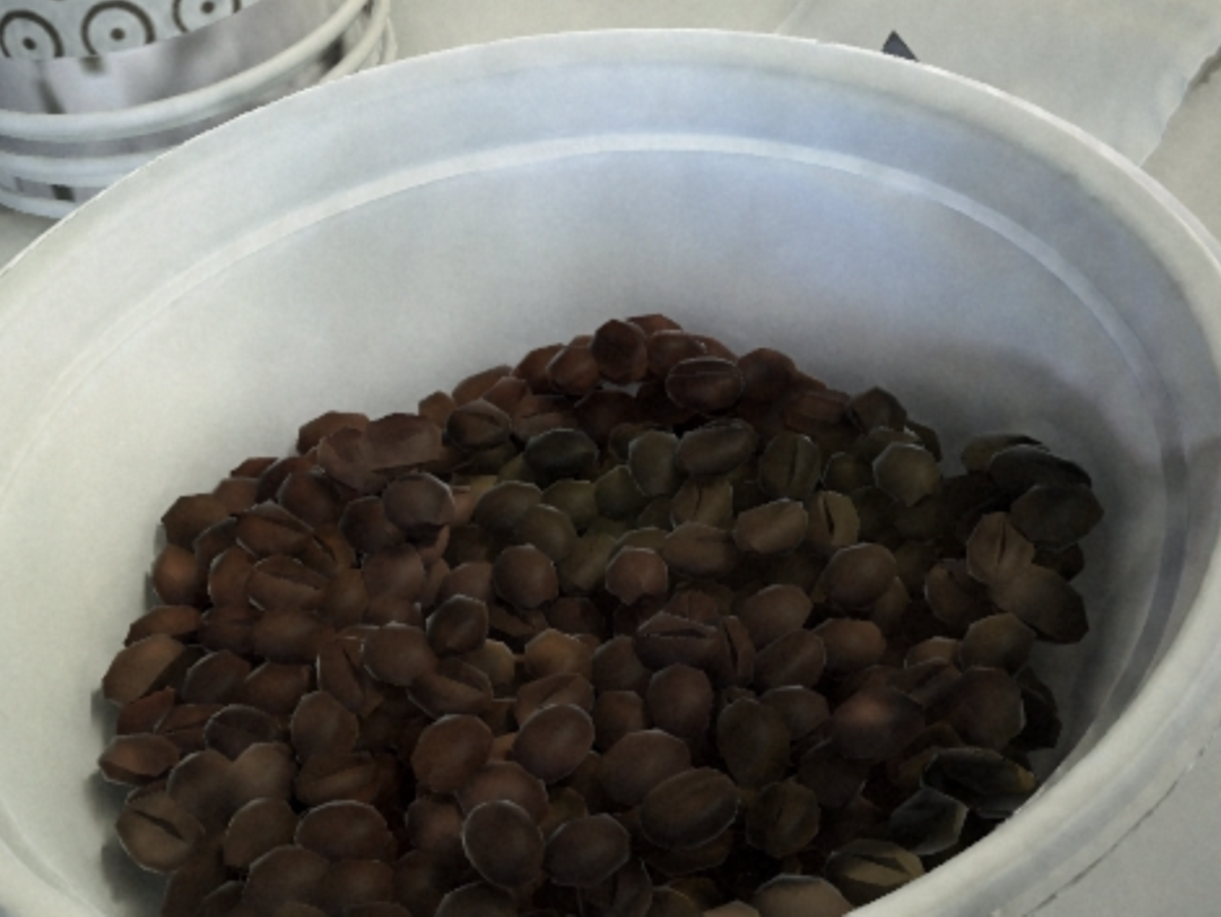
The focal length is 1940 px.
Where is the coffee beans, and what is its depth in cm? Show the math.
Location: (907, 619)
Edge pixels: (821, 579), (1070, 579)
Apparent span = 1070 - 821 = 249 px
Physical span ≈ 2.8 cm
Distance = focal length * physical span / apparent span = 1940 * 2.8 / 249 = 21.8 cm
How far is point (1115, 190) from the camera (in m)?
0.223
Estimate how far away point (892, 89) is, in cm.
24.5
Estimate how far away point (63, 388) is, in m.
0.239
